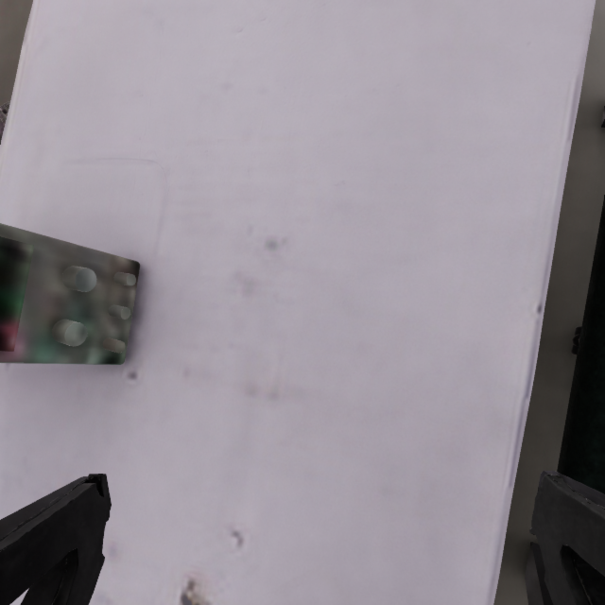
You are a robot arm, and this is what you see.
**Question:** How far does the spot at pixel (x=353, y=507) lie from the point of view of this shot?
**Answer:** 9.6 inches.

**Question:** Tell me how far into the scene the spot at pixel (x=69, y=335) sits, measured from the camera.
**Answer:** 10.4 inches.

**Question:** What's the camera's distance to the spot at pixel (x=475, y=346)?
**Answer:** 9.1 inches.

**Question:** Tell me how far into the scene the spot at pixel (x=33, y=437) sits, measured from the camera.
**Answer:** 14.1 inches.

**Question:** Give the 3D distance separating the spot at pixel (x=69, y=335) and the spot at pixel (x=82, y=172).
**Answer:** 6.9 inches.

